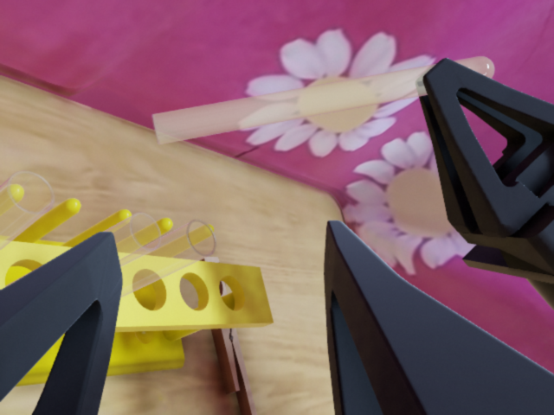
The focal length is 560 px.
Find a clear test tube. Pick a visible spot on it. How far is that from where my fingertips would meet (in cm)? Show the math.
Where the fingertips would meet: at (221, 249), depth ~ 11.8 cm
Clear test tube: at (407, 86), depth ~ 25.3 cm
Forward = object depth - fingertip depth = 25.3 - 11.8 = 13.5 cm
Right of the fingertips ~ 7.1 cm
Down from the fingertips ~ -6.3 cm
Total distance = sqrt(forward**2 + right**2 + down**2) = sqrt(13.5**2 + 7.1**2 + (-6.3)**2) = 16.5 cm
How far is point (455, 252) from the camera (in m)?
0.611
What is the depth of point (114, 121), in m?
0.451
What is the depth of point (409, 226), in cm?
65.1
